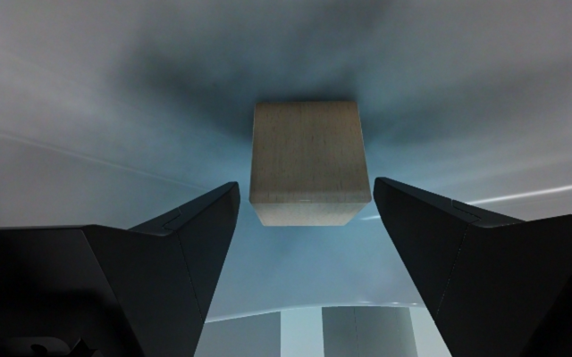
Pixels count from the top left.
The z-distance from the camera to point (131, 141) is 11.8 cm.
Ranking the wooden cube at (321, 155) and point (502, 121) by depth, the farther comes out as point (502, 121).
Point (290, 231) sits 20.9 cm from the camera.
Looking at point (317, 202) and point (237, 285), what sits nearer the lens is point (317, 202).
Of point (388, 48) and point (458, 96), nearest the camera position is point (388, 48).
